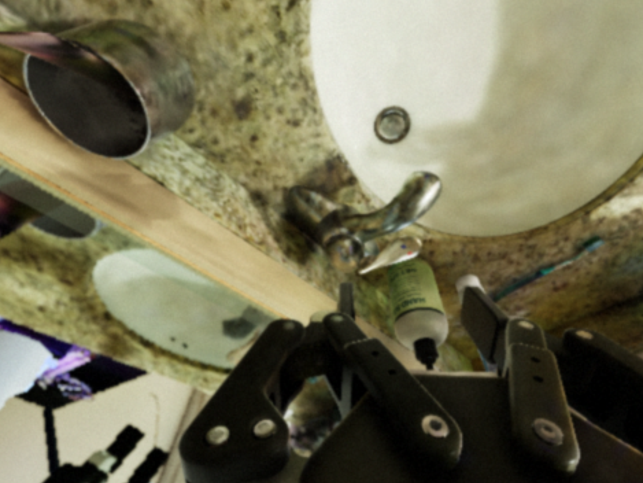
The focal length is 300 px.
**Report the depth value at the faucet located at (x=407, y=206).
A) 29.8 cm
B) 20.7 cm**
A

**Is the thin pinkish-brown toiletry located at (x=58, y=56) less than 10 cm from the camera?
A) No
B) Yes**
A

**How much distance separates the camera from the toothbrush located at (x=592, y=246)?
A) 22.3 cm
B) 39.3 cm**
B

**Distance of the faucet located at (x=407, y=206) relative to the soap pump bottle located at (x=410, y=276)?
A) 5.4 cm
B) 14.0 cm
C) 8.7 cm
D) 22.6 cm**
B

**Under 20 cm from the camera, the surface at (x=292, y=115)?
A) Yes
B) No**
B

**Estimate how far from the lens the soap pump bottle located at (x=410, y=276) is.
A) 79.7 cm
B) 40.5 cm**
B

